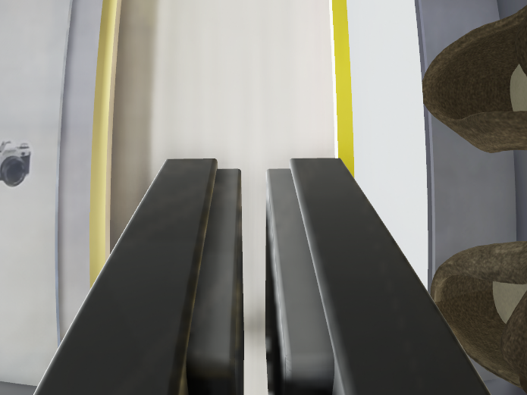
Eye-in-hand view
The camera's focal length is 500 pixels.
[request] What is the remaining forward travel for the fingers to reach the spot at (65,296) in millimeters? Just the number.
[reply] 248
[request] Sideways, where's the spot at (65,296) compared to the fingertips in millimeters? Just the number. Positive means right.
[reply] -142
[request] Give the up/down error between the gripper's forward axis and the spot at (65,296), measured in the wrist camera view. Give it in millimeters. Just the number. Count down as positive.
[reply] 177
